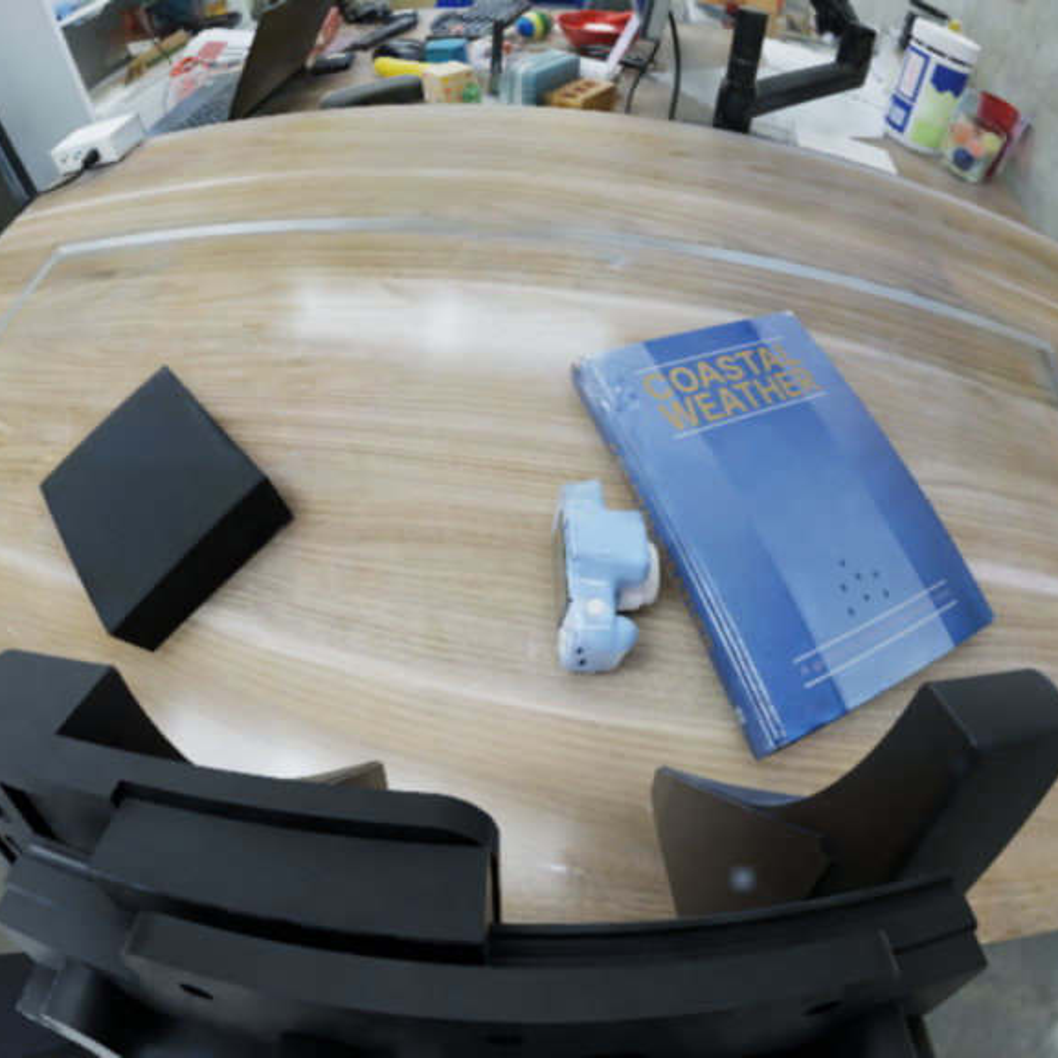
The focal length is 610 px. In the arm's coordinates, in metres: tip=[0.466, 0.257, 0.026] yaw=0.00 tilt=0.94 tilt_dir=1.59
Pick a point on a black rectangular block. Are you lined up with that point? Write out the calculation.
Black rectangular block: at (153, 460)
Going straight down, the gripper lands at: (525, 796)
Gap right in the picture ≈ -0.232 m
Gap up in the picture ≈ 0.170 m
Picture right, in the arm's axes = (cos(yaw), sin(yaw)) = (cos(0.00), sin(0.00)) = (1.000, 0.000)
Picture up, in the arm's axes = (-sin(yaw), cos(yaw)) = (0.000, 1.000)
Move = gap right · picture right + gap up · picture up = -0.232 · (1.000, 0.000) + 0.170 · (0.000, 1.000) = (-0.232, 0.170) m
New position = tip + move = (0.466, 0.257) + (-0.232, 0.170) = (0.234, 0.427) m
Length of the move = √((-0.232)² + 0.170²) = 0.288 m
Lined up (within 0.02 m)? 0.288 ≥ 0.02, so no
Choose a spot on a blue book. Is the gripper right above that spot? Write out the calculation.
Blue book: at (807, 557)
Going straight down, the gripper lands at: (525, 796)
Gap right in the picture ≈ 0.143 m
Gap up in the picture ≈ 0.112 m
Picture right, in the arm's axes = (cos(yaw), sin(yaw)) = (cos(0.00), sin(0.00)) = (1.000, 0.000)
Picture up, in the arm's axes = (-sin(yaw), cos(yaw)) = (0.000, 1.000)
Move = gap right · picture right + gap up · picture up = 0.143 · (1.000, 0.000) + 0.112 · (0.000, 1.000) = (0.143, 0.112) m
New position = tip + move = (0.466, 0.257) + (0.143, 0.112) = (0.609, 0.369) m
Length of the move = √(0.143² + 0.112²) = 0.182 m
Lined up (within 0.02 m)? 0.182 ≥ 0.02, so no
